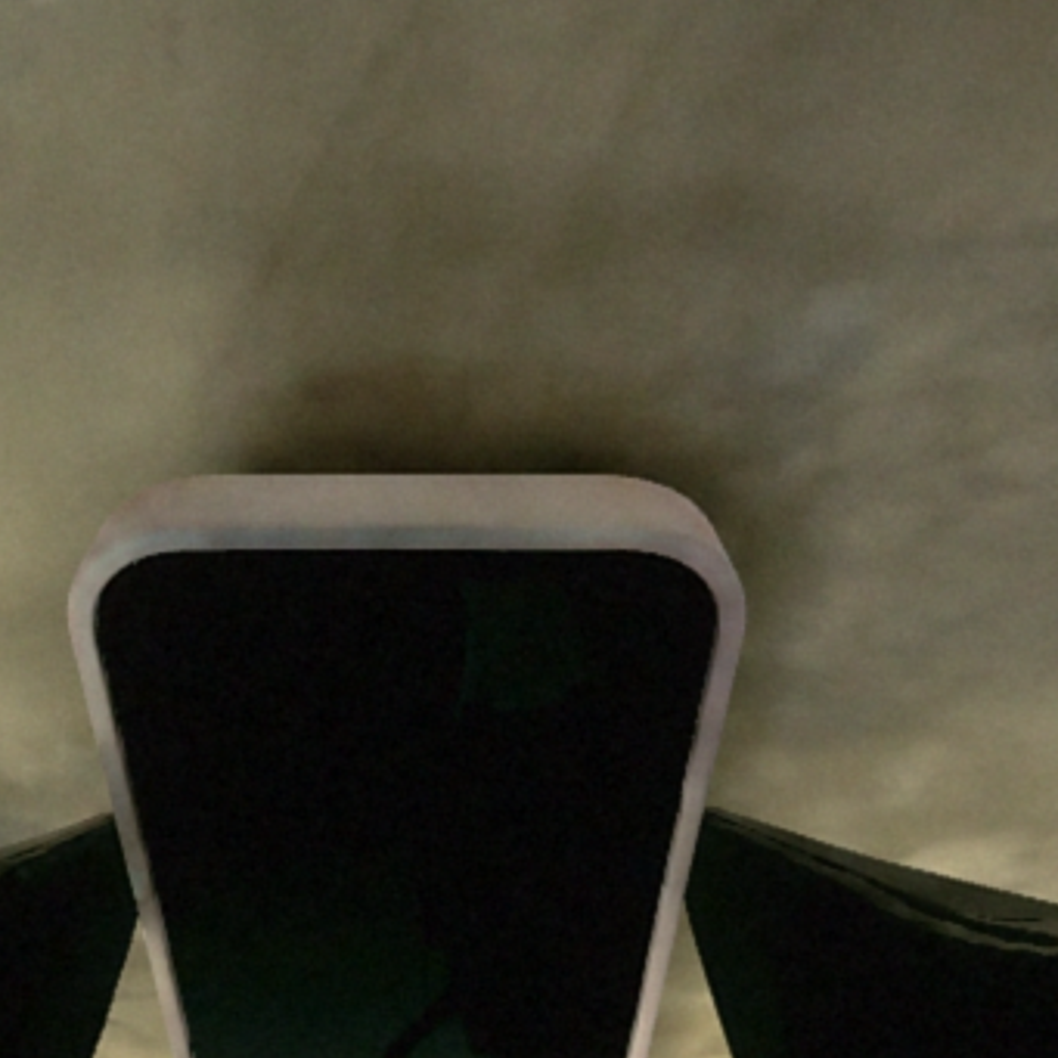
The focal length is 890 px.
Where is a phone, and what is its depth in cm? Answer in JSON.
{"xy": [333, 860], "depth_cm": 11.8}
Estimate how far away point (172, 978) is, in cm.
13.0
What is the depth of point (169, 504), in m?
0.096
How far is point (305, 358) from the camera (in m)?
0.110
